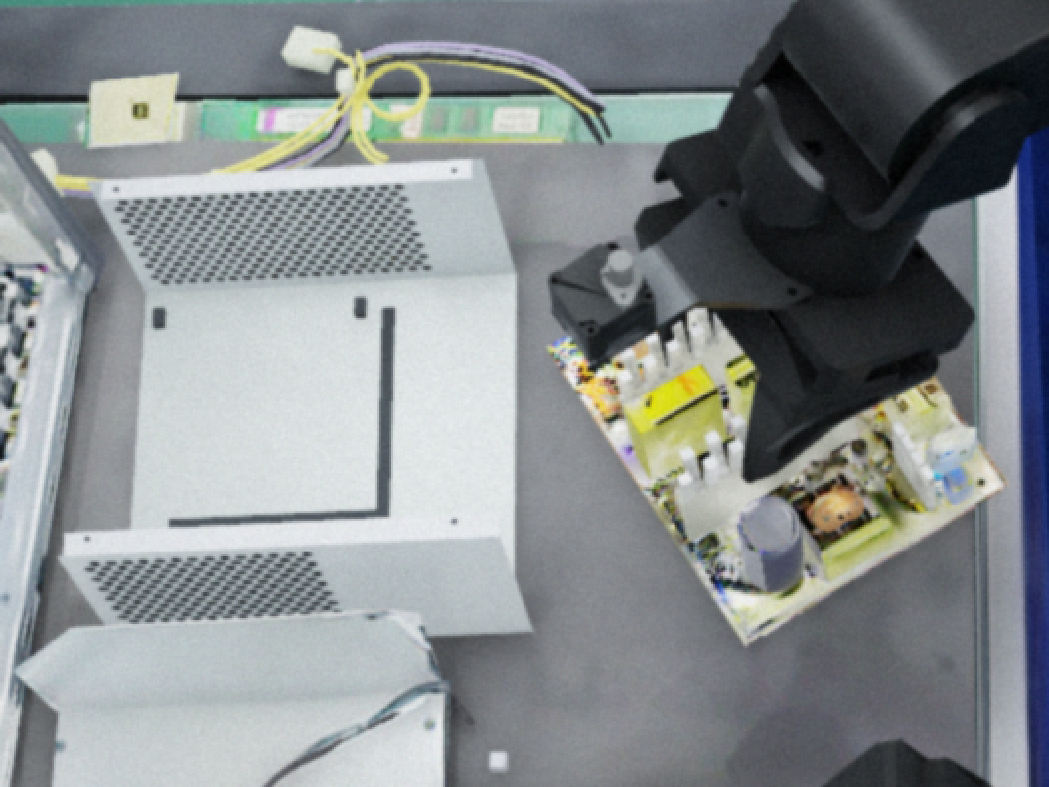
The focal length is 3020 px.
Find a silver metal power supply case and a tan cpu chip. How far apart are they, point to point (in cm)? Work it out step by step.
Silver metal power supply case: pixel (370, 406), depth ≈ 110.6 cm
Tan cpu chip: pixel (140, 112), depth ≈ 117.7 cm
Difference in the image plane ≈ 14.7 cm
Depth difference = 117.7 − 110.6 = 7.1 cm
Distance = √(difference in the image plane² + depth difference²) = √(14.7² + 7.1²) = 16.3 cm
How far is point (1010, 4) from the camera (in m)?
0.915
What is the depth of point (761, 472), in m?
1.042
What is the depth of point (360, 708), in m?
1.044
